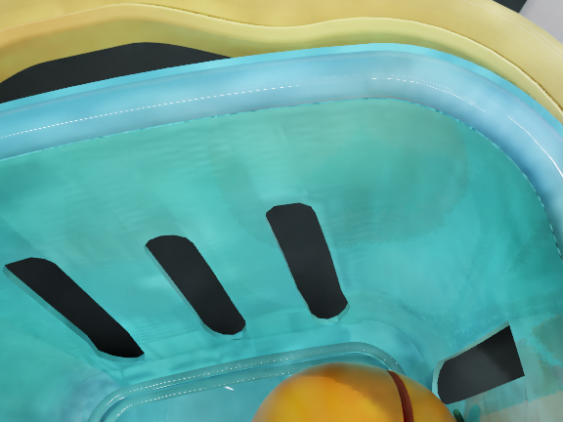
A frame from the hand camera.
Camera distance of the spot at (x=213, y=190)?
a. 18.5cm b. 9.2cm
a. 18.5cm
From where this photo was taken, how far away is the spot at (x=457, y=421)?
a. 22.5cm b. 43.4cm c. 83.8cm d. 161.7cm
a. 22.5cm
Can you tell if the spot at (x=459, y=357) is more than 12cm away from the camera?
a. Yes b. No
a. Yes
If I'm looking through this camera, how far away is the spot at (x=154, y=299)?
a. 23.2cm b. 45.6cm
a. 23.2cm
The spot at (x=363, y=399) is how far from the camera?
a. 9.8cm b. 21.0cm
b. 21.0cm
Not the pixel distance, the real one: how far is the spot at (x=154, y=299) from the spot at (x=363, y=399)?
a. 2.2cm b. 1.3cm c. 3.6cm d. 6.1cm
d. 6.1cm
